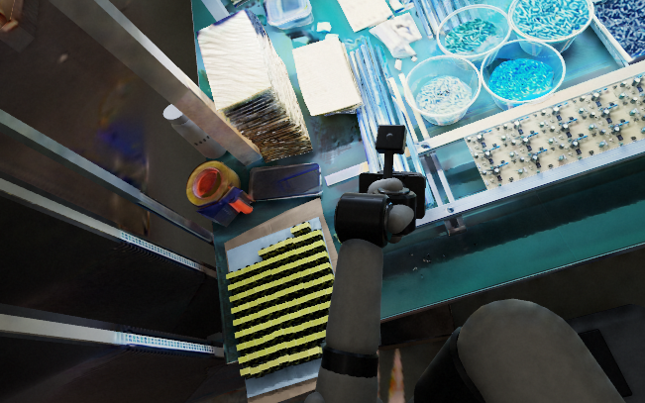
Operator: Does the gap between the lens and the point at (461, 289) exceed 0.5m? Answer yes or no.
Robot: Yes.
Operator: Can you tell how much farther the camera is from the point at (124, 187) than from the point at (410, 219) in m?
Robot: About 0.197m.
Operator: Tell which is farther away: the point at (459, 352) or the point at (103, 329).
Robot: The point at (103, 329).
